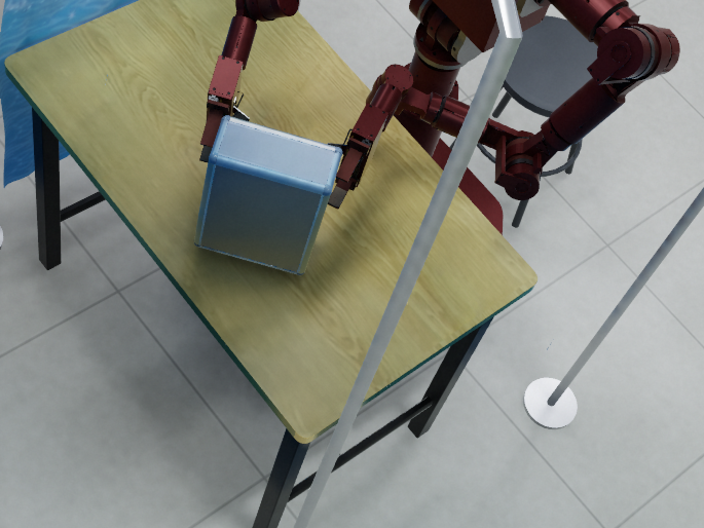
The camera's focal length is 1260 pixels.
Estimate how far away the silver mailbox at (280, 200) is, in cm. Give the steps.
Actual span ≈ 21.1 cm
Endpoints: (205, 178), (324, 213)
Span in pixels = √((324 − 205)² + (213 − 178)²) = 124 px
Distance from the camera = focal length × actual span / span in pixels = 1260 × 21.1 / 124 = 214.4 cm
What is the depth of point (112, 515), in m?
2.830
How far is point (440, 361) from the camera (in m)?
3.212
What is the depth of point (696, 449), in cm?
324.3
